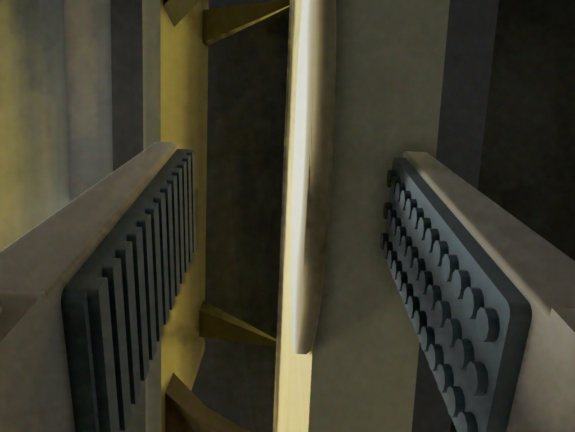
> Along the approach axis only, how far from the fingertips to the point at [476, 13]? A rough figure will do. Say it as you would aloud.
Four inches.
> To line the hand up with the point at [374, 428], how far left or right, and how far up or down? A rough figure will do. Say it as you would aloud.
One inch right, two inches down.
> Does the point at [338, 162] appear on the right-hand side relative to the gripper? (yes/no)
Yes.
